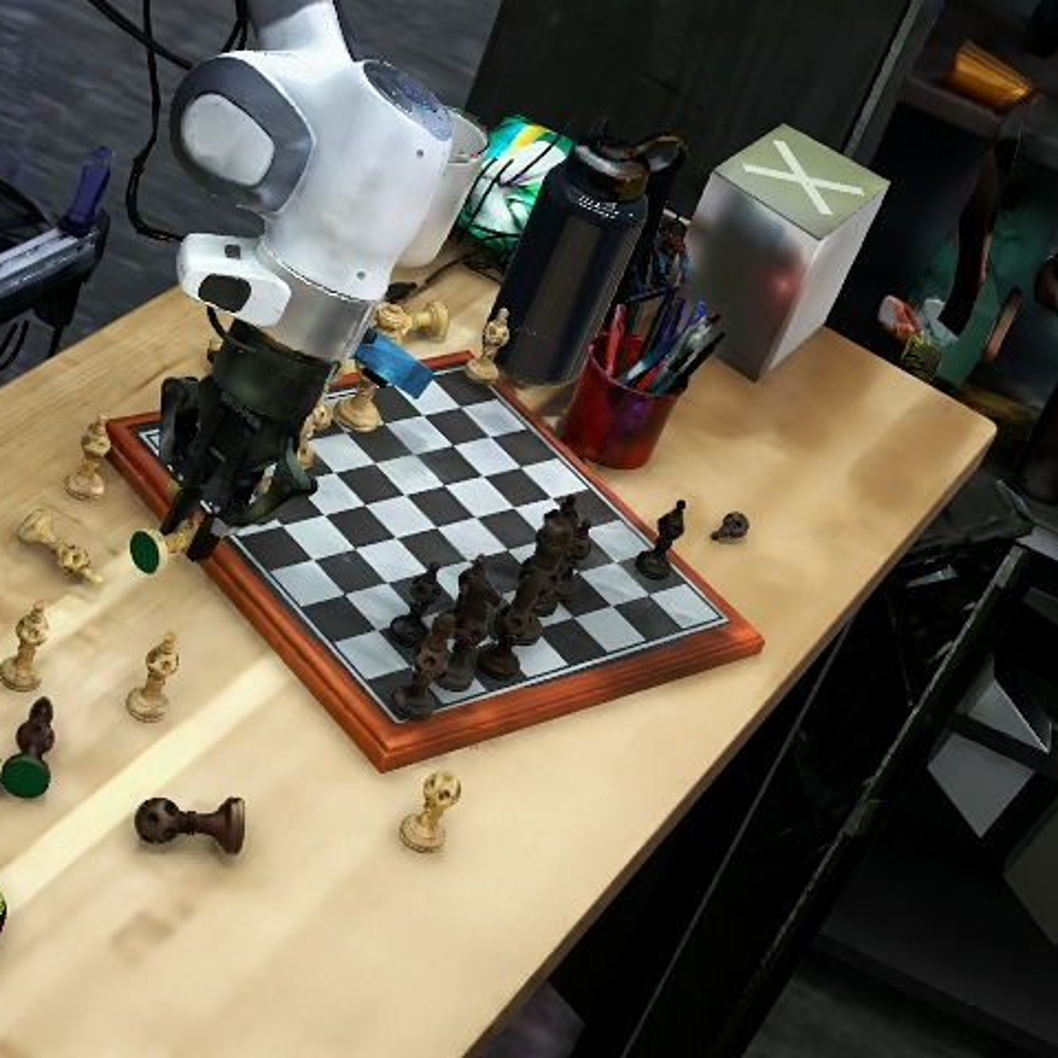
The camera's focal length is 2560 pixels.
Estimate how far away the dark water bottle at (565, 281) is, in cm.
210.5
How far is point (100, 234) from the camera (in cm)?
235.0
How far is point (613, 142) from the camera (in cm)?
206.0
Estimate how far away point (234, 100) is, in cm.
161.3
